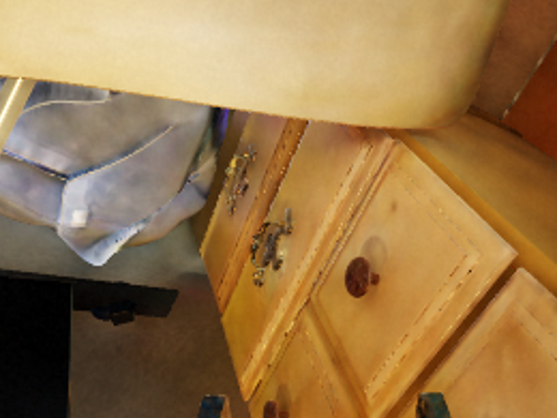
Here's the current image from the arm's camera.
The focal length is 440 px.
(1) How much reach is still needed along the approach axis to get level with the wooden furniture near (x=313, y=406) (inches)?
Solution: Looking down the gripper's axis, the fingertips are behind the wooden furniture near (x=313, y=406) by 7.7 inches.
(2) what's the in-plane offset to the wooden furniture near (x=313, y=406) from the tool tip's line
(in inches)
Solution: In its own frame, the gripper should go toward the wooden furniture near (x=313, y=406) by 0.4 inches to the left and 7.6 inches down.
